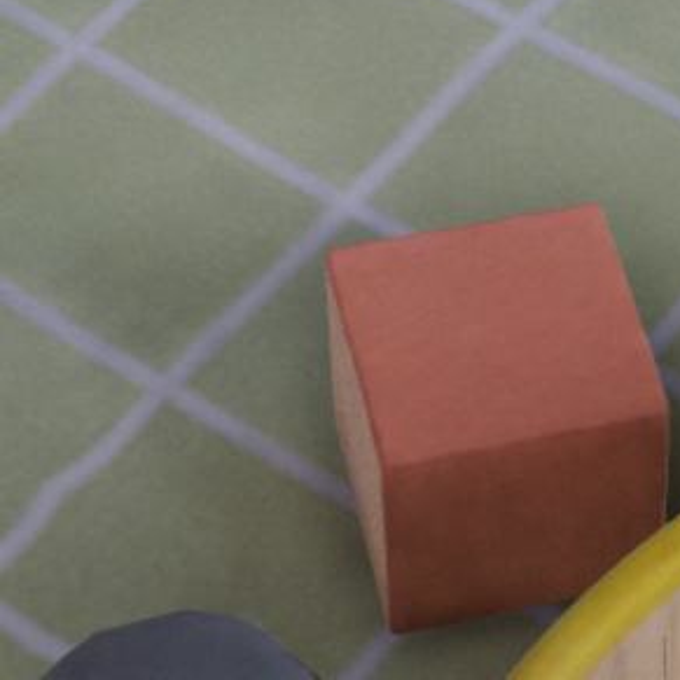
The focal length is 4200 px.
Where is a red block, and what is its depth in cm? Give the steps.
Pixel: (566, 407)
Edge pixels: (462, 227), (541, 605)
Span in pixels = √((541 - 462)² + (605 - 227)²) = 386 px
Actual span ≈ 4.8 cm
Depth = focal length × actual span / span in pixels = 4200 × 4.8 / 386 = 52.2 cm
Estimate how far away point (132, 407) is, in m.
0.54
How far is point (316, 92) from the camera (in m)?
0.58
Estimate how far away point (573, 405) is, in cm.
49.8
